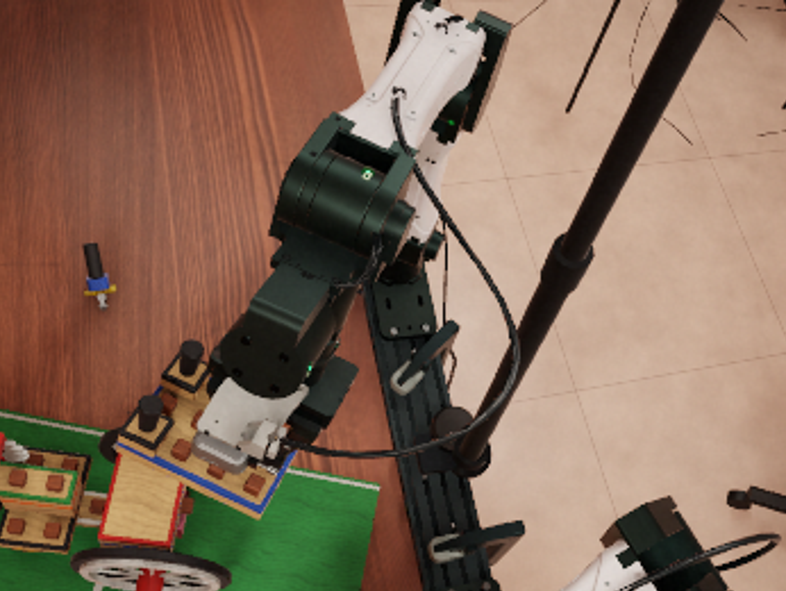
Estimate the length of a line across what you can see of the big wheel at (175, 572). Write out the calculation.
Real size ≈ 13.9 cm
Edge pixels: (80, 572), (231, 572)
Size in pixels = 231 - 80 = 151 px
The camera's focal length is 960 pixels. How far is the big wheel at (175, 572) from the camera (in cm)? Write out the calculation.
Depth = focal length * real size / size in pixels = 960 * 13.9 / 151 = 88.4 cm
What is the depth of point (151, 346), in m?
1.100
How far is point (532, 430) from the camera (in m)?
2.172
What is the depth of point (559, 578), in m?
2.033
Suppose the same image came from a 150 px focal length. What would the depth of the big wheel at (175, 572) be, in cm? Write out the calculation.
Depth = focal length * real size / size in pixels = 150 * 13.9 / 151 = 13.8 cm
